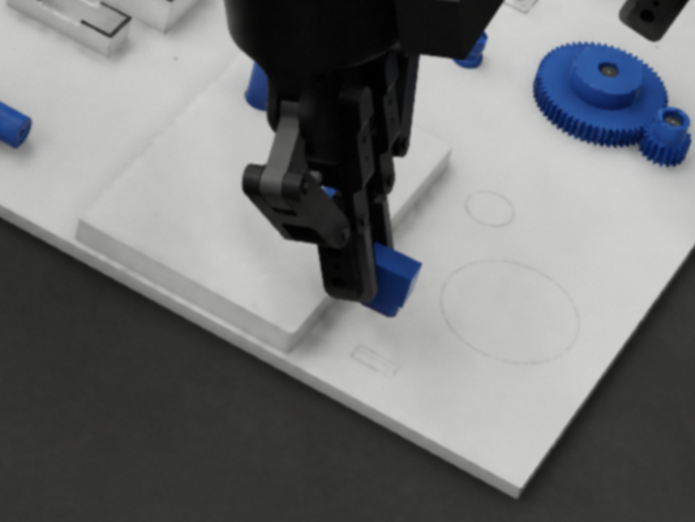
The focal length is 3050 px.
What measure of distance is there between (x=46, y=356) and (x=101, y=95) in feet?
0.52

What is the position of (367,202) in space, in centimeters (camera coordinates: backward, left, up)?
(-121.6, -0.8, 2.3)

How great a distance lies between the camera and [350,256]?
4.009 ft

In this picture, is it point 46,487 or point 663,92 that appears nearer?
point 46,487

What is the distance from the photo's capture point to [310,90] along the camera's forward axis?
1155 millimetres

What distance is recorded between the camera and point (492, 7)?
1124 mm

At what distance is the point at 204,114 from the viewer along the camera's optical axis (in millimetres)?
1340

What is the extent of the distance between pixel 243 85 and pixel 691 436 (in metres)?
0.25

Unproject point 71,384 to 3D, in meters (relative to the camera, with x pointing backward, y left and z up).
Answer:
(-1.239, 0.112, -0.050)

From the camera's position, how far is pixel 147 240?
1277 mm

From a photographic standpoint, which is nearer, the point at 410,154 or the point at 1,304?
the point at 1,304

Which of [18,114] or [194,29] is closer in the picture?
[18,114]

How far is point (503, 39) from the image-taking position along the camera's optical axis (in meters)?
1.44

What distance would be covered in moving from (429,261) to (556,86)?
0.435 ft

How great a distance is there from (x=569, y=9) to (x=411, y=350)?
25.7 cm

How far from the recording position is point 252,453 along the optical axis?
1.23 metres

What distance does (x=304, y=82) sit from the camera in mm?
1153
